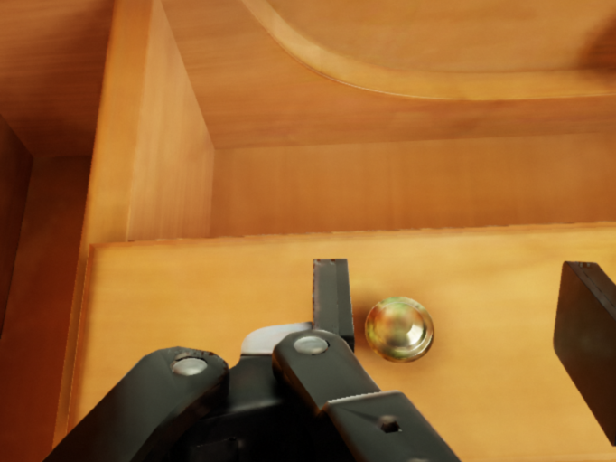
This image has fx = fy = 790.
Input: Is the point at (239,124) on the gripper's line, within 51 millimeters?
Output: No
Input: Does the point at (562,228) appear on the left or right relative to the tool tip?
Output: right
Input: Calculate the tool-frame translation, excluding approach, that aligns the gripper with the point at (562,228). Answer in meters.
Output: 0.055 to the right; 0.018 down
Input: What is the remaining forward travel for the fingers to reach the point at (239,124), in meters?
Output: 0.289
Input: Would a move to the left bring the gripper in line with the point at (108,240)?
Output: Yes
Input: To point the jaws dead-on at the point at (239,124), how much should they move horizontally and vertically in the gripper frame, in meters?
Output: 0.071 to the left; 0.023 down
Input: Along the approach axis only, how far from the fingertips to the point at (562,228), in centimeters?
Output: 9.4
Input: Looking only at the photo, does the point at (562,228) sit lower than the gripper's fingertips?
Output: No
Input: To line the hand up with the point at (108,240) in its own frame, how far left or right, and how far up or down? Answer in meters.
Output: 0.106 to the left; 0.031 down
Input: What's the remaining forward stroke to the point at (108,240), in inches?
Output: 4.9
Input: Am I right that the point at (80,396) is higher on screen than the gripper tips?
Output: No
